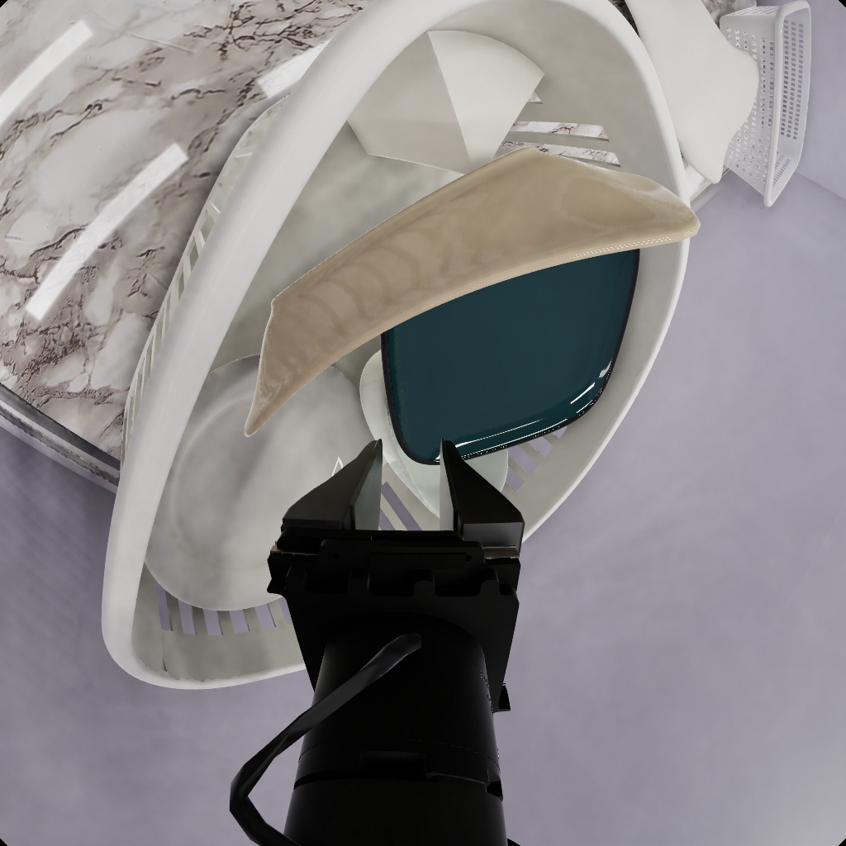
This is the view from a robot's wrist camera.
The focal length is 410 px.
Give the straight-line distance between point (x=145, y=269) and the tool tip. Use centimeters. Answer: 19.3 cm
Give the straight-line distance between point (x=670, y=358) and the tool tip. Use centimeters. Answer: 38.2 cm
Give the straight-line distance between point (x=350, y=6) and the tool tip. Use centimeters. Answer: 27.6 cm
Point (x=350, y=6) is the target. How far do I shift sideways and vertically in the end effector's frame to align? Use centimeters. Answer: 3.6 cm to the left and 27.3 cm up
